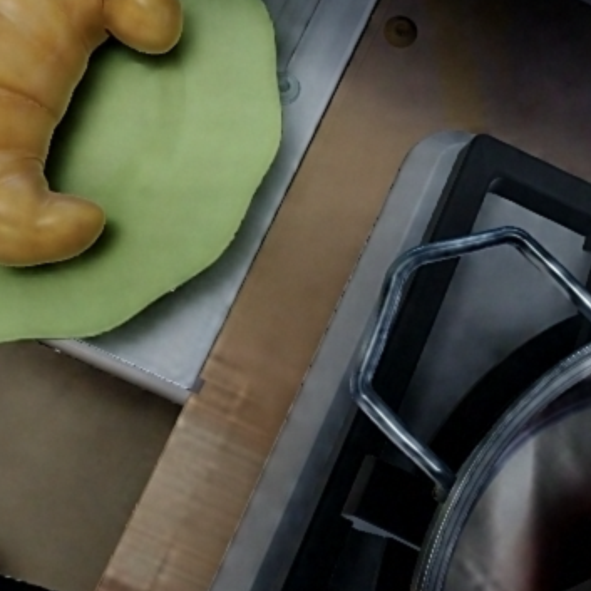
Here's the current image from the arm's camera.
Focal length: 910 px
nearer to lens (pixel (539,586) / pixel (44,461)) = pixel (539,586)
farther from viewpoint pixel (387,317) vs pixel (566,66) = pixel (566,66)
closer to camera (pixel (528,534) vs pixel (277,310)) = pixel (528,534)
